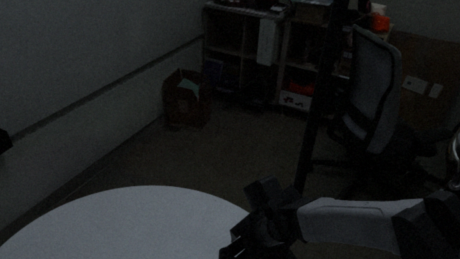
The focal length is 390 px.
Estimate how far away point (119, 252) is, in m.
1.13
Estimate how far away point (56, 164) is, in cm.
220.7
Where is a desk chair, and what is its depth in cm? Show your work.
Location: (380, 126)
Endpoints: (336, 109), (439, 141)
Size in the image = √((439 − 336)² + (141 − 109)²) = 108 px
Real size ≈ 58.7 cm
Distance = focal length × real size / size in the image = 390 × 58.7 / 108 = 212.0 cm
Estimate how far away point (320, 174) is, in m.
2.62
